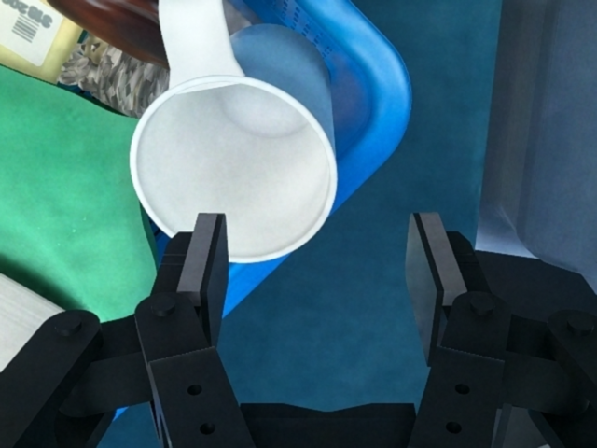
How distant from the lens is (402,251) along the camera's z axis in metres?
0.429

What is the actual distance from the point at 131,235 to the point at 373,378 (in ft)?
0.652

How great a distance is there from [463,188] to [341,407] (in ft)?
0.557

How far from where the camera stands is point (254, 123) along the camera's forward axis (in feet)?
1.196

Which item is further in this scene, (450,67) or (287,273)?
(287,273)

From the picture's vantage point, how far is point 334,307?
0.445m

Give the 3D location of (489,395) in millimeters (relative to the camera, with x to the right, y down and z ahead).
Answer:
(32, 29, 115)

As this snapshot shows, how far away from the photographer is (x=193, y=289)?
0.494 feet

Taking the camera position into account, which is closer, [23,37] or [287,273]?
[23,37]

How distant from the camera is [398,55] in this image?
0.962 feet

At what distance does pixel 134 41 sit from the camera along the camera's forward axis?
0.979 feet

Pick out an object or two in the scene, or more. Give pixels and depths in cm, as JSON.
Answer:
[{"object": "light blue cup", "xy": [215, 136], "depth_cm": 34.2}]

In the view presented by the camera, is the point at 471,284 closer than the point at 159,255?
Yes

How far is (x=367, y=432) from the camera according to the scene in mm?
116

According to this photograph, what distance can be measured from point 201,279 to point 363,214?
10.95 inches

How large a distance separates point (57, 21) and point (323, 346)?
253mm

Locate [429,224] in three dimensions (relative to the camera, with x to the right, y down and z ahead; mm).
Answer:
(33, 0, 174)

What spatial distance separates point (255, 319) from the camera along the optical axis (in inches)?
17.89
